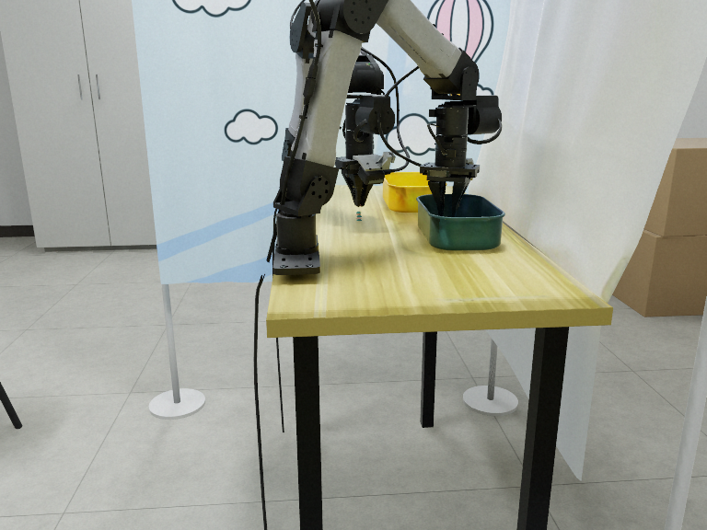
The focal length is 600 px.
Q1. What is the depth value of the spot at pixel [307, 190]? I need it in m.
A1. Somewhere near 0.90 m.

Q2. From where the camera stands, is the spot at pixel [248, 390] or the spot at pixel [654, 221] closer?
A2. The nearer one is the spot at pixel [248, 390].

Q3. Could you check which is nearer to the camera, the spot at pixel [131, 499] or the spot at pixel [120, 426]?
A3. The spot at pixel [131, 499], by the look of it.

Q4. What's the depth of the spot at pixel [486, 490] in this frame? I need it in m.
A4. The depth is 1.55 m.

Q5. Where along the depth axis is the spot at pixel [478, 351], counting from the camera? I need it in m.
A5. Around 2.35 m.

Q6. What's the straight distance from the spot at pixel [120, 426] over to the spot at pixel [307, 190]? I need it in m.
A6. Just about 1.31 m.

